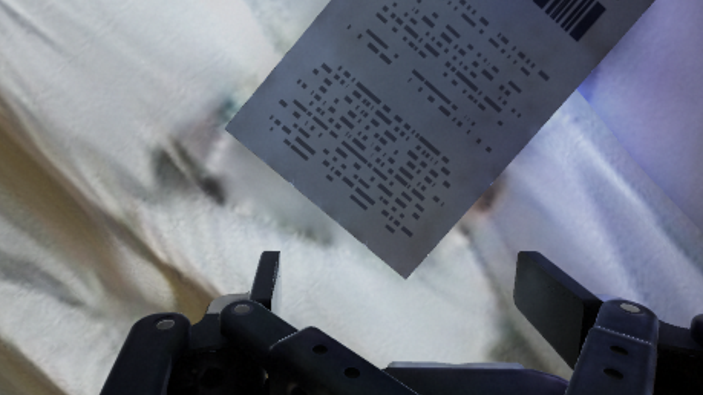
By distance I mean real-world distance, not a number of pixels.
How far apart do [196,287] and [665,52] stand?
0.30 meters

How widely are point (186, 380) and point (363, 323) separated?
147 mm

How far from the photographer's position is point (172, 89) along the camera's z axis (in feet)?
0.69

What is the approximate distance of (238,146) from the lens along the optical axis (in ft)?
0.73

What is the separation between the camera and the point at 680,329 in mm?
124

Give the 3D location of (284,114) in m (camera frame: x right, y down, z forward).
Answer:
(-0.037, -0.044, 0.213)

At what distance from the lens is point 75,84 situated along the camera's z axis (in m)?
0.20

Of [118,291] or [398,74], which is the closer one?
[398,74]

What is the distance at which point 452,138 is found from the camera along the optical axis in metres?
0.23

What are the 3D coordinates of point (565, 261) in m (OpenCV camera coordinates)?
(0.113, 0.032, 0.248)

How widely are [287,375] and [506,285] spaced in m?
0.19

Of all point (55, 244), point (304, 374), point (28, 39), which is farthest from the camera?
point (55, 244)

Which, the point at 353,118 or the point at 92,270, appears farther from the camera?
the point at 92,270

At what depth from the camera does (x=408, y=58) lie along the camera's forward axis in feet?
0.71

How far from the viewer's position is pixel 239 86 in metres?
0.22

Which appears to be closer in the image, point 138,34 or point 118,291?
point 138,34

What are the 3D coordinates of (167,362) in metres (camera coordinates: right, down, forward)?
(-0.041, 0.035, 0.091)

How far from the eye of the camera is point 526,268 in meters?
0.16

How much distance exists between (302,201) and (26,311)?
18.1 centimetres

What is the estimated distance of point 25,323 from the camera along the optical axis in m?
0.24

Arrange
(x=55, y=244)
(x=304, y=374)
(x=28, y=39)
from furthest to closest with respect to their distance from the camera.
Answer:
(x=55, y=244) → (x=28, y=39) → (x=304, y=374)

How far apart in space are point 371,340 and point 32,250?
0.21 meters

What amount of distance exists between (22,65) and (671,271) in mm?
375
